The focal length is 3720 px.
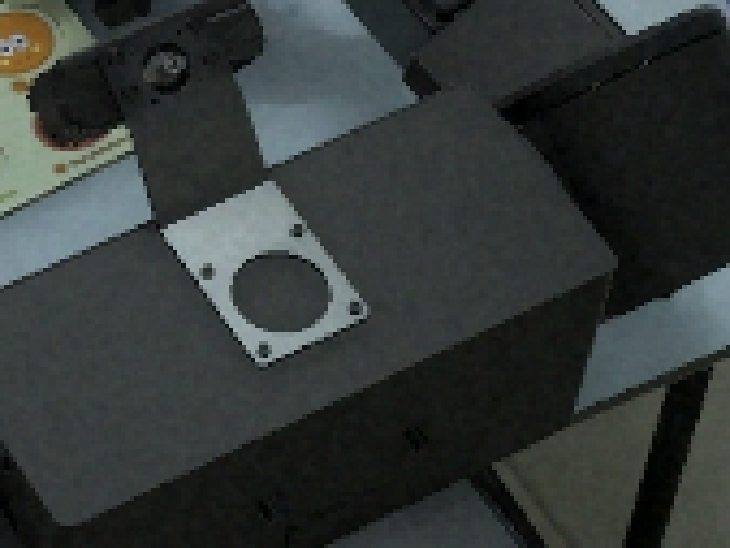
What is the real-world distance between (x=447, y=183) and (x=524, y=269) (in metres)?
0.051

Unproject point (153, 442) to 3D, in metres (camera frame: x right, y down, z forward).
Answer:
(-0.081, 0.065, 1.423)

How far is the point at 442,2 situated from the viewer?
199.0 cm

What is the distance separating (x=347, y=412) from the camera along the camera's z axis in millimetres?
1456

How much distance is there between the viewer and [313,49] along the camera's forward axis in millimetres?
2202

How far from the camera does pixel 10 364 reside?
143.7 cm

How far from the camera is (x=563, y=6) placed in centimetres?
196.5

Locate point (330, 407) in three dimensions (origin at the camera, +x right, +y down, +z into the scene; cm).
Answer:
(-1.3, 5.2, 144.5)

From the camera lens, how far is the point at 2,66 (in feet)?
7.103

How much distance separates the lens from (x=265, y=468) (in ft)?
4.766

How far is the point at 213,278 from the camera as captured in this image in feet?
4.813

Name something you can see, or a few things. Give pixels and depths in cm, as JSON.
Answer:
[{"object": "wooden fruit puzzle board", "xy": [6, 170], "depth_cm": 211.8}]
